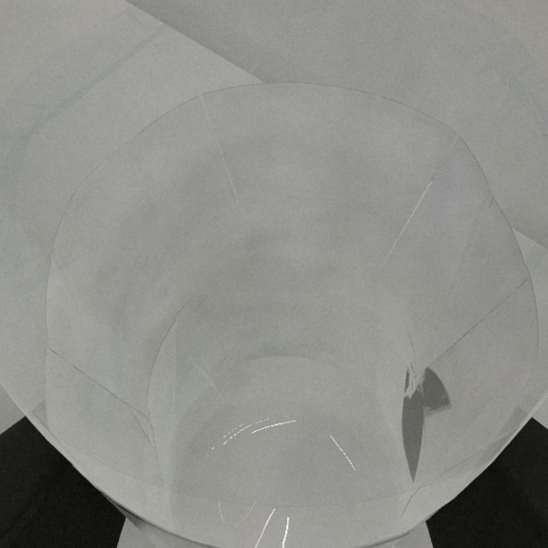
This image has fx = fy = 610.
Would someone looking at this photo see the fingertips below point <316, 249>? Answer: Yes.
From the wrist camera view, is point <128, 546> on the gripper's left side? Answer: Yes.
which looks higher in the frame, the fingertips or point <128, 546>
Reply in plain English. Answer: The fingertips are higher in the frame.
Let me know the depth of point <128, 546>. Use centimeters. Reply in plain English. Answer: 18.0 cm, roughly.
